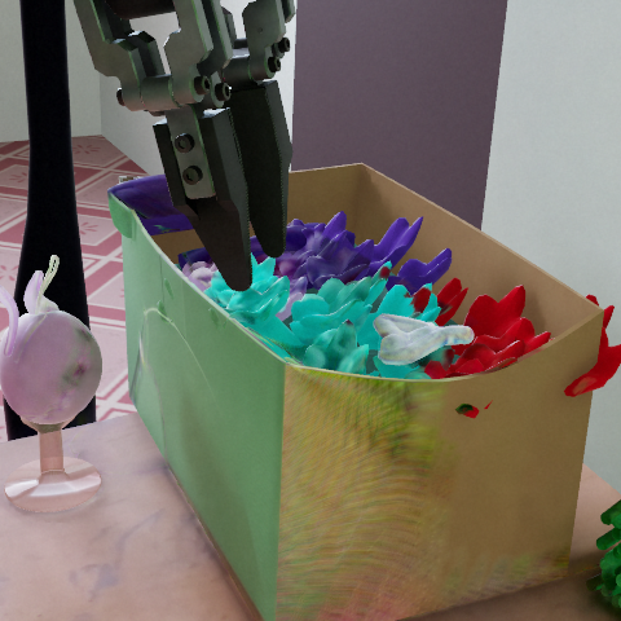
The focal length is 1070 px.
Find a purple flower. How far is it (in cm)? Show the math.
Pixel: (333, 228)
Endpoints: (279, 267), (345, 227)
Apparent span = √((345 − 279)² + (267 − 227)²) = 77 px
Physical span ≈ 4.1 cm
Depth = focal length × physical span ÷ apparent span = 1070 × 4.1 ÷ 77 = 57.0 cm
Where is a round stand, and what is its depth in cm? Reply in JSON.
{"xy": [42, 484], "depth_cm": 56.7}
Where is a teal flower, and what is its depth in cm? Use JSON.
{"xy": [251, 307], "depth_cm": 47.4}
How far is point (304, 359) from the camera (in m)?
0.46
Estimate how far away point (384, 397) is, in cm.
43.9
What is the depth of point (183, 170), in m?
0.33
